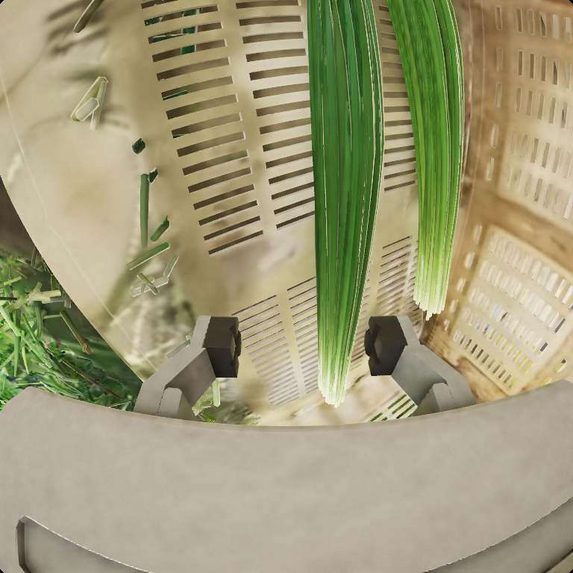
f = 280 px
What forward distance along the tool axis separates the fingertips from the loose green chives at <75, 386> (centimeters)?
2.9 centimeters

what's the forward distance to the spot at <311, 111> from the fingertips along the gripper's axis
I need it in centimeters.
9.6 centimeters

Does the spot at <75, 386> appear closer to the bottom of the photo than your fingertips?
yes

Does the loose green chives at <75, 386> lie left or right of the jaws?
left

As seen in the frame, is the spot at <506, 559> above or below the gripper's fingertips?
below

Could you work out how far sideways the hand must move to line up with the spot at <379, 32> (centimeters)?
right: 5.4 centimeters

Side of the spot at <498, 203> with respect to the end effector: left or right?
right

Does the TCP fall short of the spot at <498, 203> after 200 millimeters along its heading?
no

